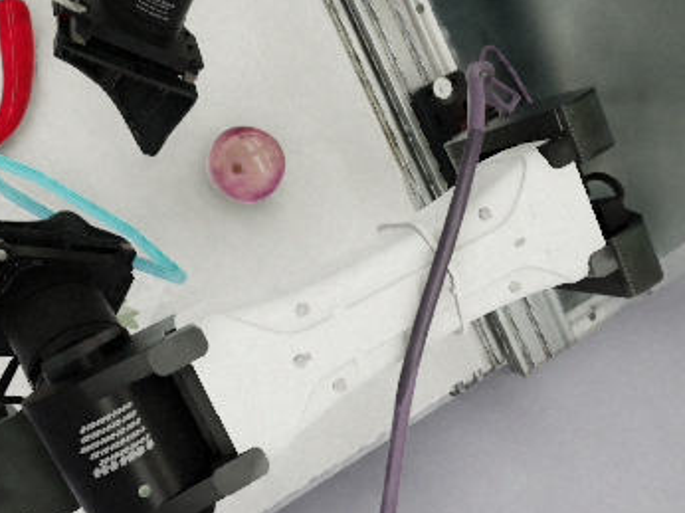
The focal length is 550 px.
Operator: What would you say the width of the purple onion at (238,149) is?
Robot: 8.2 cm
